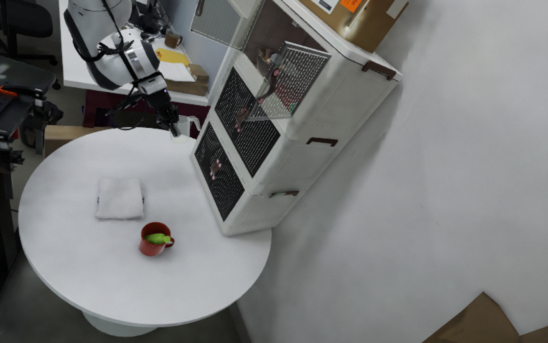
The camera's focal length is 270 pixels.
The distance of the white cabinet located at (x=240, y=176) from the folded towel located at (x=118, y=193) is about 17.5 in.
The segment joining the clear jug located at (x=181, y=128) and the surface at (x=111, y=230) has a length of 16.3 in.
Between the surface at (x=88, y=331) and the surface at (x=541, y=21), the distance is 77.4 in.
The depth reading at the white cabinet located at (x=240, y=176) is 39.3 in.
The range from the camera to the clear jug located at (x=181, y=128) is 38.2 in.
